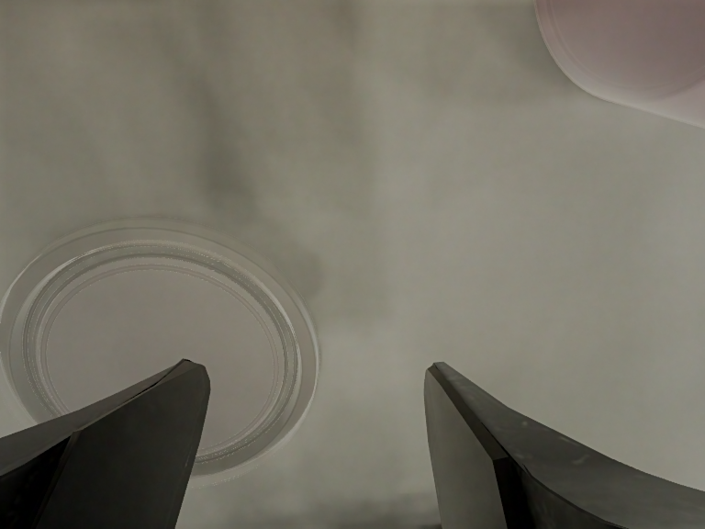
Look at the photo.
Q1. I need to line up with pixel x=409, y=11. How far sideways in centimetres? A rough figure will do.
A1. Right 3 centimetres

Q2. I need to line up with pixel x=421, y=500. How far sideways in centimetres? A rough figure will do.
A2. Right 4 centimetres

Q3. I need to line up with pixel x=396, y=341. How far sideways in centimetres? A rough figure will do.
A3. Right 3 centimetres

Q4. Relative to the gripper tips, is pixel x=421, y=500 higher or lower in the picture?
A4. Lower

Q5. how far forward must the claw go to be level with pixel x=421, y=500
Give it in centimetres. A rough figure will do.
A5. 2 centimetres

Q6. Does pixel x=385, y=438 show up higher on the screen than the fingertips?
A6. No

